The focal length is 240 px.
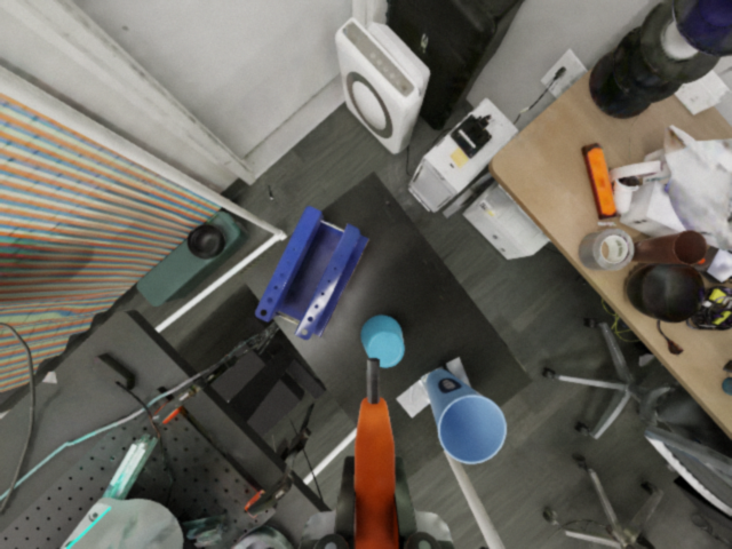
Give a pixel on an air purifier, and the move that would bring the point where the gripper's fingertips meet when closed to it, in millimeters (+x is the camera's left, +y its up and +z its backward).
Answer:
[376, 50], offset (-40, 997, -834)

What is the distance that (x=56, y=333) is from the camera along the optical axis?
3.638ft

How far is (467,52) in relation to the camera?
0.946 meters

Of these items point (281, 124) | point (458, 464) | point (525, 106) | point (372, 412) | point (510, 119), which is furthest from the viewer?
point (281, 124)

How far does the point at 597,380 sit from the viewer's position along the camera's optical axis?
1.297 m

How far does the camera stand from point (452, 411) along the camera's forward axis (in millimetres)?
410

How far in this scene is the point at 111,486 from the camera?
0.393 m

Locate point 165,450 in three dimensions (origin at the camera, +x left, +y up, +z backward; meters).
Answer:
(0.354, -0.310, -0.422)

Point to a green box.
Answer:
(159,284)

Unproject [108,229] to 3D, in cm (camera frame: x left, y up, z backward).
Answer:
(95.5, 16.7, -88.5)

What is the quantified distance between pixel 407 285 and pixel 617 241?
26.57 inches

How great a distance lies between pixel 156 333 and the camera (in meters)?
0.445

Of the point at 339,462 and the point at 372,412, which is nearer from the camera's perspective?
the point at 372,412

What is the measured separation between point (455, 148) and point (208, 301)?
1544mm

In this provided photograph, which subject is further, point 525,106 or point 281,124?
point 281,124

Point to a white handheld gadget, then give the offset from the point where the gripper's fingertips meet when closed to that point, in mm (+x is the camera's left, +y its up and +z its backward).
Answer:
[626, 183], offset (-707, 351, -531)

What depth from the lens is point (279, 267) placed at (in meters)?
0.366

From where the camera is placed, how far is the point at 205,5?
758 millimetres

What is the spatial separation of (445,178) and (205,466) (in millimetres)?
1166

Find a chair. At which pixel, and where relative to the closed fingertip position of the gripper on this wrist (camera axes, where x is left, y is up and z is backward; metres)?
(711, 483), offset (-1.262, -0.661, -0.753)

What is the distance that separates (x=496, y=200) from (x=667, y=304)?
28.47 inches
